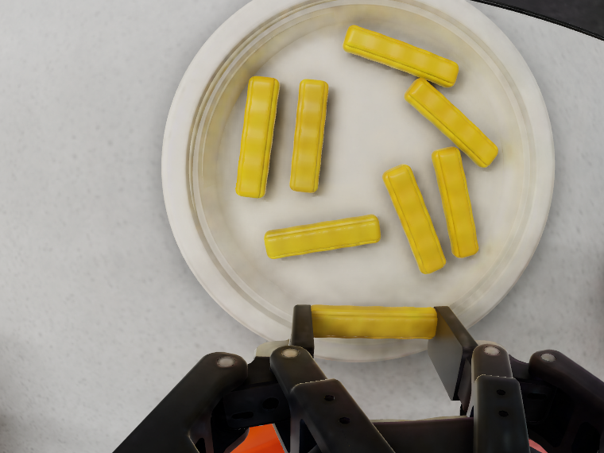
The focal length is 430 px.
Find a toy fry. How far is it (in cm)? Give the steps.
Pixel: (313, 141)
Edges: (303, 192), (314, 79)
Apparent span = √((314 − 303)² + (192 − 79)²) = 114 px
Actual span ≈ 4.9 cm
Distance = focal length × actual span / apparent span = 430 × 4.9 / 114 = 18.5 cm
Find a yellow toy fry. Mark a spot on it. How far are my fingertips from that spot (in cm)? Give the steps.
Where the fingertips would meet: pixel (370, 324), depth ≈ 17.2 cm
Yellow toy fry: pixel (280, 242), depth ≈ 19.2 cm
Forward = object depth − fingertip depth = 19.2 − 17.2 = 2.0 cm
Right of the fingertips ≈ -3.7 cm
Down from the fingertips ≈ -3.4 cm
Straight-line distance = √(forward² + right² + down²) = √(2.0² + (-3.7)² + (-3.4)²) = 5.4 cm
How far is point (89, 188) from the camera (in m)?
0.20
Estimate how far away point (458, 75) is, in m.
0.17
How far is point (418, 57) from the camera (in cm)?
16.5
